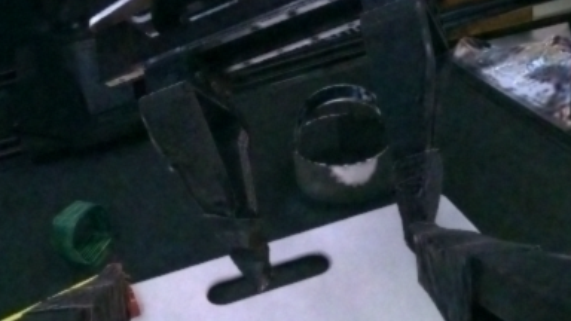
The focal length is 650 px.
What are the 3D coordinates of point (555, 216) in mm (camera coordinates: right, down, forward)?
(175, 36, 442)

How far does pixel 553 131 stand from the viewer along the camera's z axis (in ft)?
1.723

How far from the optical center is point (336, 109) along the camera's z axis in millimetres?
593

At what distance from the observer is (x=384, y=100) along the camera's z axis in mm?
207

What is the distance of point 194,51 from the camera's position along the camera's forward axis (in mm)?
246

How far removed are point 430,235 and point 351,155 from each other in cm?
39.4

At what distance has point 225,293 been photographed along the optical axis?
41.5cm

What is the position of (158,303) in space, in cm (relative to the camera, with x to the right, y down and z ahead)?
(-8.0, 9.0, 40.5)

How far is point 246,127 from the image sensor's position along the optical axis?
10.76 inches

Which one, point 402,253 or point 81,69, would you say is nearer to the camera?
point 402,253

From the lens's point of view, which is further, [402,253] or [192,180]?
[402,253]

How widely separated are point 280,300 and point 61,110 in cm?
31.9

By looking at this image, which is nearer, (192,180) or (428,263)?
(428,263)

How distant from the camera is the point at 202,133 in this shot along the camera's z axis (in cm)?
22.9

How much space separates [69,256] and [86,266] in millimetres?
15

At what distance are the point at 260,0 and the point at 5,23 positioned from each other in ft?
2.107

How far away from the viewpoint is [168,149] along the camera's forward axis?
23.1 centimetres
